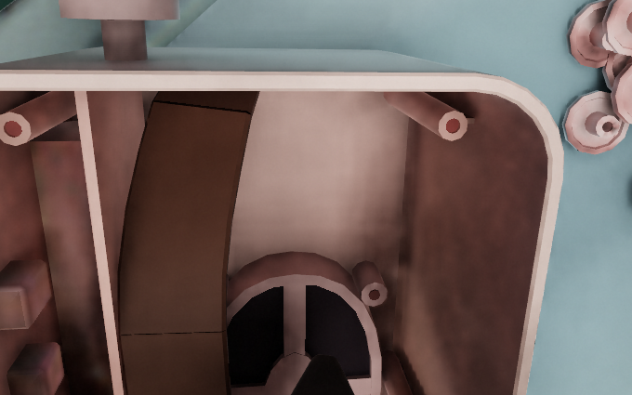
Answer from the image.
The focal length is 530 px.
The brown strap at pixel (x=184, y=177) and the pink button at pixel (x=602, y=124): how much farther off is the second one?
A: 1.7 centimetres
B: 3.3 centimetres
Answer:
B
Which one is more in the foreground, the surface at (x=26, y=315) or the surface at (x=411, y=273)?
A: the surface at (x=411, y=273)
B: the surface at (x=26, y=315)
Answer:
B
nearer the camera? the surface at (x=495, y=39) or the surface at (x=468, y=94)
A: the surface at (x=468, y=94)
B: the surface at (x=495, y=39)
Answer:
A
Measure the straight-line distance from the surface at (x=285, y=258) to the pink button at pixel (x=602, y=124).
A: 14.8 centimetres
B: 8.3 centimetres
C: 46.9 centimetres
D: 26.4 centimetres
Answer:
B
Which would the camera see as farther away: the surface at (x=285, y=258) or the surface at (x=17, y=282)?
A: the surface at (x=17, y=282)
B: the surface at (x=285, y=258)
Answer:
B
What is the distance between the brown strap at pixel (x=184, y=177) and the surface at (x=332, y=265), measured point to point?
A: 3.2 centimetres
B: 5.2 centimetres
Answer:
B
